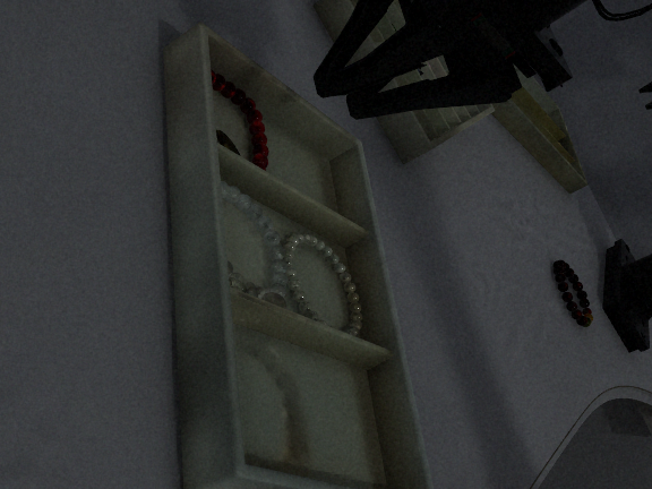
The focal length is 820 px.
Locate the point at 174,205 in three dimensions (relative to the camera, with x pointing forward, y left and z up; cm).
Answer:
(36.3, 6.6, 1.7)

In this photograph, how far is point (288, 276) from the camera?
40.4cm

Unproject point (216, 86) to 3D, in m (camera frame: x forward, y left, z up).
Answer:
(0.426, 0.056, 0.081)

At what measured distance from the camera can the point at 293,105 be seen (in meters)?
0.460

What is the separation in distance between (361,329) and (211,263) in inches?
5.19

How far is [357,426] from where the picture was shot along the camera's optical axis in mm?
400

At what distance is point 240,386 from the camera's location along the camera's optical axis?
34.3 cm

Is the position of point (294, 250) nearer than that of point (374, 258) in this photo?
Yes

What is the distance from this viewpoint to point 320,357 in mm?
401

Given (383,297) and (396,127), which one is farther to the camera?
(396,127)

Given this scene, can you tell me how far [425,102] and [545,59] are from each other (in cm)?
6.0

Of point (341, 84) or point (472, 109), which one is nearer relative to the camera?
point (341, 84)

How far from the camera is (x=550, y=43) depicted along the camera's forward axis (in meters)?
0.378

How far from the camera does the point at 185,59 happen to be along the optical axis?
1.317ft

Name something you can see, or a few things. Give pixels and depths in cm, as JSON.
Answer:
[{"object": "white bead bracelet", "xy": [339, 266], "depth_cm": 44.6}, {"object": "dark red bead bracelet", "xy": [560, 271], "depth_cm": 80.8}]

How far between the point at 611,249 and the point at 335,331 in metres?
0.768

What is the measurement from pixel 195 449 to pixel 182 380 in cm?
2.9

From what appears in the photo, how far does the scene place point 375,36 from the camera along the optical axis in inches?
25.06
